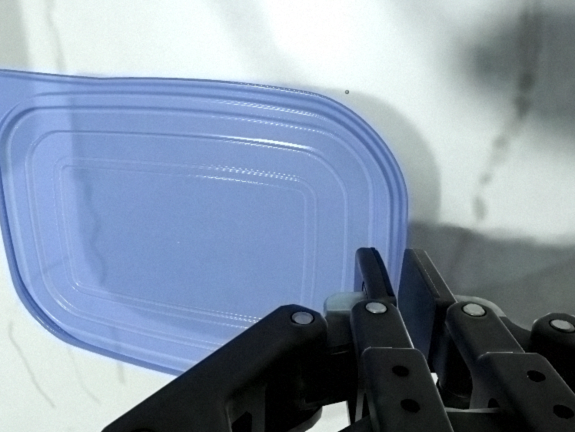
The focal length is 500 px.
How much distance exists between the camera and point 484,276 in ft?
0.660

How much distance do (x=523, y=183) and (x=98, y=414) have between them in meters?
0.252

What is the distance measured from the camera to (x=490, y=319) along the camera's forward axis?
0.392ft

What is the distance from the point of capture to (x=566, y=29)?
0.167 meters

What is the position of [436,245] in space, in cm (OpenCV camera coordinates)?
(5.9, 1.2, 20.2)

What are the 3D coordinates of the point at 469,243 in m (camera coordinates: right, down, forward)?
(0.071, 0.011, 0.199)

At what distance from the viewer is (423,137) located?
0.190 m

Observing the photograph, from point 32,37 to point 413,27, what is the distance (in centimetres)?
16.6

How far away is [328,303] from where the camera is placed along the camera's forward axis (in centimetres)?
13.5

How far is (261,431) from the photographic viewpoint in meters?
0.106

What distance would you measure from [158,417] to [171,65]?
15.9 cm

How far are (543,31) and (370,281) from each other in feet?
0.346

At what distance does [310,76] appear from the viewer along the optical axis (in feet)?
0.638

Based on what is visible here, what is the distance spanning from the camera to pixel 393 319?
0.386ft

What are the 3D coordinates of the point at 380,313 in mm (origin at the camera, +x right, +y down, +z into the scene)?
(22, 23, 120)

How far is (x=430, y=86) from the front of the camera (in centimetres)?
18.4

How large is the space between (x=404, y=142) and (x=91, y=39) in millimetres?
140
